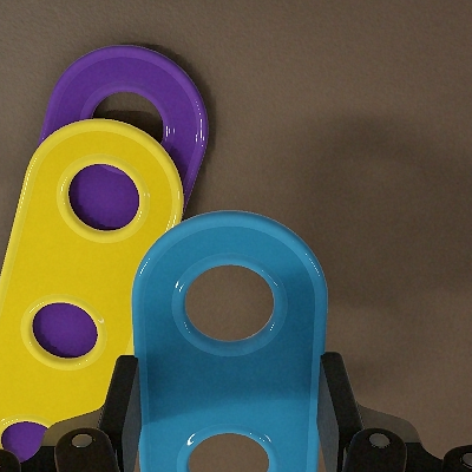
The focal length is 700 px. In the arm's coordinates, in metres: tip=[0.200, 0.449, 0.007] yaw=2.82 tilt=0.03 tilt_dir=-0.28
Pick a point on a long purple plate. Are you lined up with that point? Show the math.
Long purple plate: at (188, 103)
Spot straight below the gripper: (232, 294)
Error right in the image: about -0.014 m
Error up in the image: about 0.068 m
Image right, in the arm's axes = (cos(yaw), sin(yaw)) = (cos(2.82), sin(2.82)) = (-0.949, 0.316)
Image up, in the arm's axes = (-sin(yaw), cos(yaw)) = (-0.316, -0.949)
Move = error right * image right + error up * image up = -0.014 * (-0.949, 0.316) + 0.068 * (-0.316, -0.949) = (-0.008, -0.069) m
Goal = tip + move = (0.200, 0.449) + (-0.008, -0.069) = (0.192, 0.380) m
Length of the move = sqrt((-0.008)^2 + (-0.069)^2) = 0.069 m
Lined up (within 0.02 m)? 0.069 >= 0.02, so no
